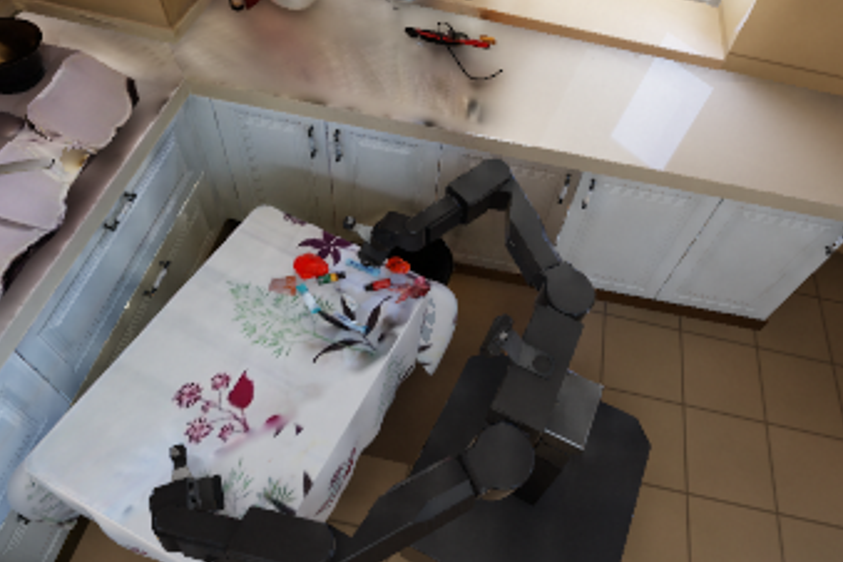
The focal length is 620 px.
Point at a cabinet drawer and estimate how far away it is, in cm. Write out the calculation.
Position in the image: (115, 252)
Opposite edges: (42, 376), (196, 145)
Size in pixels = √((196 − 42)² + (376 − 145)²) = 278 px
Physical size ≈ 80.6 cm
Distance = focal length × physical size ÷ size in pixels = 620 × 80.6 ÷ 278 = 179.8 cm
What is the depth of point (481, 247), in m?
2.268
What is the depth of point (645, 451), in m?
1.827
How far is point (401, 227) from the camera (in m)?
1.458
